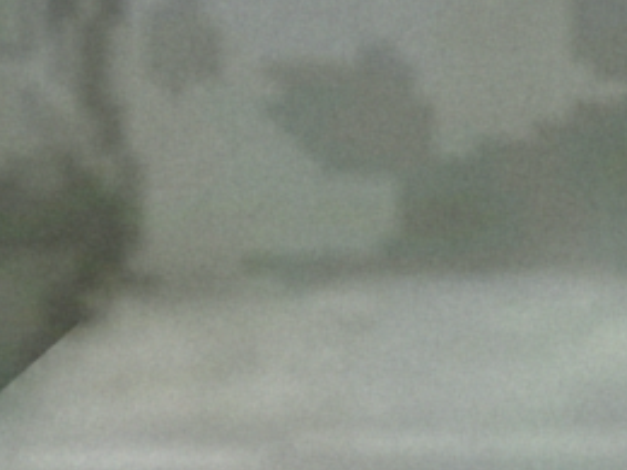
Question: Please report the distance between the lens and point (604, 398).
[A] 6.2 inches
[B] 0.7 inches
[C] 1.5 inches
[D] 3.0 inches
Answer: [C] 1.5 inches

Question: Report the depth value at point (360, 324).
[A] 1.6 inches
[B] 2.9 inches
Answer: [A] 1.6 inches

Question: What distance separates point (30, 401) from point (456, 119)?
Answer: 0.6 inches.

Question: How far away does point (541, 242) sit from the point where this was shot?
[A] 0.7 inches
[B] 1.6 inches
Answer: [B] 1.6 inches

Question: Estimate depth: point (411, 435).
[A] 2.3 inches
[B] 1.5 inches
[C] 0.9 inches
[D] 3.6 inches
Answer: [B] 1.5 inches

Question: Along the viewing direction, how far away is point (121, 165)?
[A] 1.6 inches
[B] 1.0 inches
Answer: [A] 1.6 inches

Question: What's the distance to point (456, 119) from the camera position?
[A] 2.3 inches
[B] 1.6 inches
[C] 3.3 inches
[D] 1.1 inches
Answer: [B] 1.6 inches

